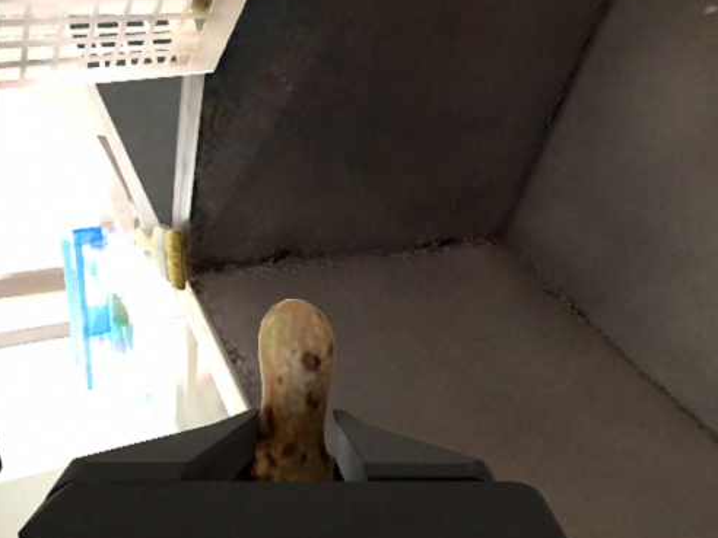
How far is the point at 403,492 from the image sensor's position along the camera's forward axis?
84mm

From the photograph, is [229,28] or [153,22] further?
[229,28]

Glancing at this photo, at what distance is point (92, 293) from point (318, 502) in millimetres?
1983

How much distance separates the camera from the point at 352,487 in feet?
0.277

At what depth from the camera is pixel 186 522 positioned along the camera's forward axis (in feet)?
0.258

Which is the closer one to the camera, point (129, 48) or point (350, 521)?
point (350, 521)

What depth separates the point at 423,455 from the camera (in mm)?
97

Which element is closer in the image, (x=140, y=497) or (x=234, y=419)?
(x=140, y=497)

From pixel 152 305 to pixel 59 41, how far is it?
1650 mm

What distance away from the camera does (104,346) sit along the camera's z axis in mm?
1822

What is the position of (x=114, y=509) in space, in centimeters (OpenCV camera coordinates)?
(-3.3, 3.2, 8.0)

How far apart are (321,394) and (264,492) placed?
65mm

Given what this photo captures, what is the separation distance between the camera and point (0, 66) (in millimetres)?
358

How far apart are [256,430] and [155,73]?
342mm

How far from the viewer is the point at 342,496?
0.273 feet

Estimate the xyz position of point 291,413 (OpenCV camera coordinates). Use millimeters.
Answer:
(-16, 34, 146)

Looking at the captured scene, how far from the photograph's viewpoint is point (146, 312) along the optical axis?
1.901m
